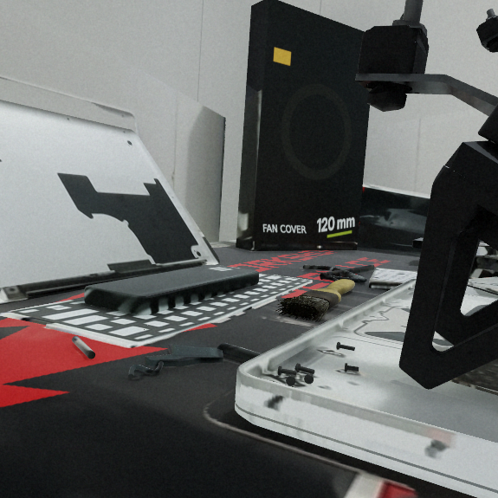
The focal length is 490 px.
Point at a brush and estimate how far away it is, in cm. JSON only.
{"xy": [304, 302], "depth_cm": 36.7}
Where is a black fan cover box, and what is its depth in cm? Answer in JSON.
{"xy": [294, 148], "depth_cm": 80.4}
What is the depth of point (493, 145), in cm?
17.6
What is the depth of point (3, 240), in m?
0.39
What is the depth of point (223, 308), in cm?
37.4
